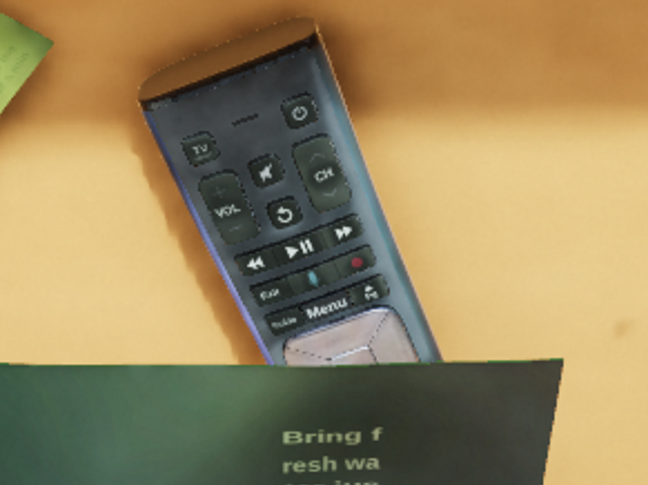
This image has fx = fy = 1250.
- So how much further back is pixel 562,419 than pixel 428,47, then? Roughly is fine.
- 6 centimetres
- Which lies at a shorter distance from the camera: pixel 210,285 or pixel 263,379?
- pixel 263,379
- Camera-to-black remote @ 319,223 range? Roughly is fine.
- 33 centimetres
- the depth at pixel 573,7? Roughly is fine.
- 34 centimetres
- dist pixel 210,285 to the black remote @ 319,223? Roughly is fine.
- 5 centimetres
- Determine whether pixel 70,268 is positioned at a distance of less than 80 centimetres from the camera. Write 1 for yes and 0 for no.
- 1
